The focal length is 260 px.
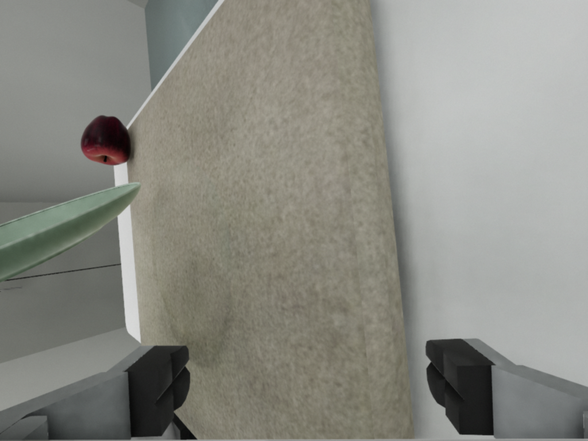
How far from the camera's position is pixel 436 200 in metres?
0.160

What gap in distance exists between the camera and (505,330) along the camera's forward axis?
13.9 cm

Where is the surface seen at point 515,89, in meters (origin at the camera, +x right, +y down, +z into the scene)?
(0.113, -0.067, 0.132)

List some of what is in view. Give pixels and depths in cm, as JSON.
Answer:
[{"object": "green plate", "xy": [76, 217], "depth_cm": 13.9}, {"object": "red apple", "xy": [98, 146], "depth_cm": 38.8}]

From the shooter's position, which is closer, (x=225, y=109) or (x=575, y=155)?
(x=575, y=155)

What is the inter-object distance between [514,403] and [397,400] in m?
0.110

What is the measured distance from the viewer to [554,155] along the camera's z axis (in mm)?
123

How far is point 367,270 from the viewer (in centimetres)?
14.9

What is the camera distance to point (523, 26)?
12.9 cm

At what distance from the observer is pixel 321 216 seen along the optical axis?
15.9 cm

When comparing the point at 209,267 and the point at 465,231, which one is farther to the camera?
the point at 209,267

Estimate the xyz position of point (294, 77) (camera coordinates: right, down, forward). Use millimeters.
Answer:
(0, -94, 168)

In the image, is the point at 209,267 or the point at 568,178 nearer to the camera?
the point at 568,178

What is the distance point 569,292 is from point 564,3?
134 millimetres

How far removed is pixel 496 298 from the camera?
0.463ft

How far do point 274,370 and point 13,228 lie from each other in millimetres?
265

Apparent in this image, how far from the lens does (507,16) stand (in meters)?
0.133

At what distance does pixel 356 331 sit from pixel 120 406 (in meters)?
0.115
